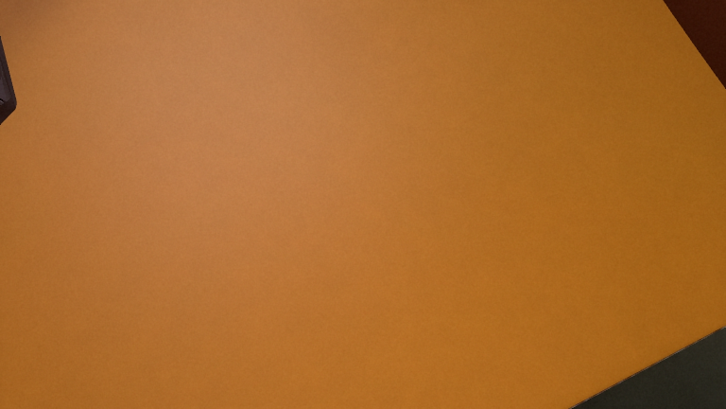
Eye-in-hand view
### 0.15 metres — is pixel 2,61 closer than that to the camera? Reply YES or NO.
YES

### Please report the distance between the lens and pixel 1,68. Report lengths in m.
Pixel 1,68 sits about 0.092 metres away.

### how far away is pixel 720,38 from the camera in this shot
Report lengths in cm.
Pixel 720,38 sits about 21.8 centimetres away.

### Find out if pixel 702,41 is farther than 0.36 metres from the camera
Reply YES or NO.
NO

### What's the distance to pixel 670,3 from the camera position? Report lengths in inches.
Estimated at 8.9 inches.

